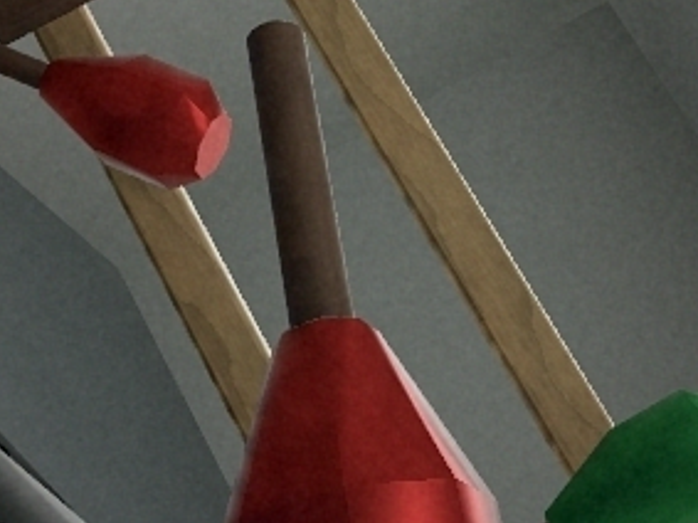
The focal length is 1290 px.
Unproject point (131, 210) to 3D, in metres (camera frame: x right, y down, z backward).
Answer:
(-0.036, -0.008, -0.218)

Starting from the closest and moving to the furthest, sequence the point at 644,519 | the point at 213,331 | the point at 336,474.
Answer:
the point at 336,474 < the point at 644,519 < the point at 213,331

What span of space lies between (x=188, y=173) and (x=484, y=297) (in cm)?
5.6

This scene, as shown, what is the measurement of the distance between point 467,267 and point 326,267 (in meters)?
0.13

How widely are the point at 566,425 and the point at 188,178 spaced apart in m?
0.07

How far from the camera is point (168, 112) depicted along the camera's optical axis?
171 mm

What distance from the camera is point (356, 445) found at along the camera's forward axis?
68 mm

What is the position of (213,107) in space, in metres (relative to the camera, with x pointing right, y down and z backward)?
(-0.018, -0.021, -0.175)

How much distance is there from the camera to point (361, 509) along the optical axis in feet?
0.21

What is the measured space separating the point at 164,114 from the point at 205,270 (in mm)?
47

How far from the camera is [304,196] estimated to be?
0.08 m

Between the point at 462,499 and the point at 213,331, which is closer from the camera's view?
the point at 462,499

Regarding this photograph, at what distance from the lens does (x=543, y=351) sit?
203mm

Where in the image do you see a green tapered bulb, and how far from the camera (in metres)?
[669, 497], 0.148 metres

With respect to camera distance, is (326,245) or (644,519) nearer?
(326,245)

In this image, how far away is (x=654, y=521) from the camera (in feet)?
0.49

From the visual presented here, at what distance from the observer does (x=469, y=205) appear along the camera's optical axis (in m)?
0.21

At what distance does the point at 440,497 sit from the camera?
6.7cm
